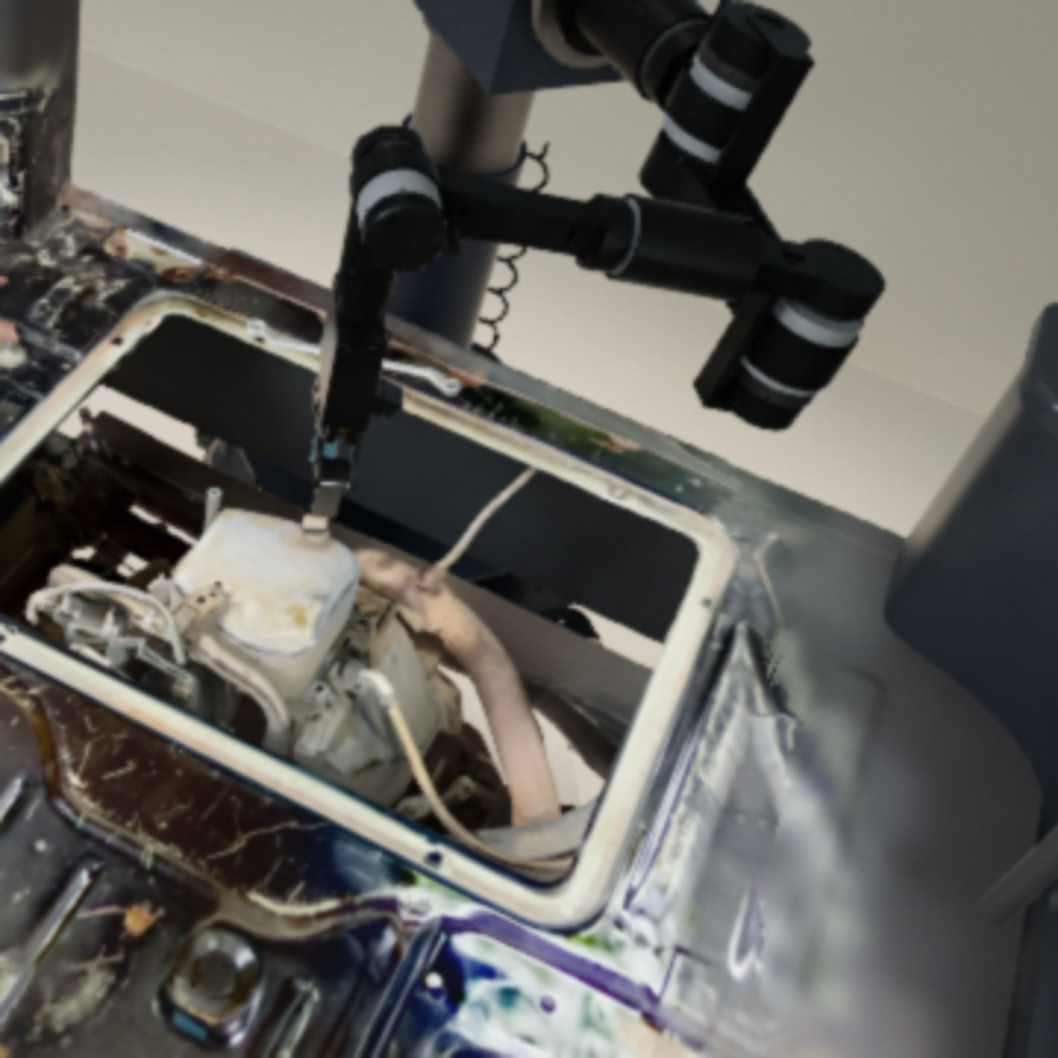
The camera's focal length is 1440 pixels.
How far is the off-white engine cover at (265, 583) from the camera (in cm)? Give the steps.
True size ≈ 17.2 cm
Endpoints: (202, 535), (343, 643)
Size in pixels = √((343 − 202)² + (643 − 535)²) = 178 px
Distance from the camera = focal length × true size ÷ size in pixels = 1440 × 17.2 ÷ 178 = 139.1 cm
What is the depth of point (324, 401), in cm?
120.3
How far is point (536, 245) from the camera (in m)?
1.09
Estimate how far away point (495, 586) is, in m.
2.23
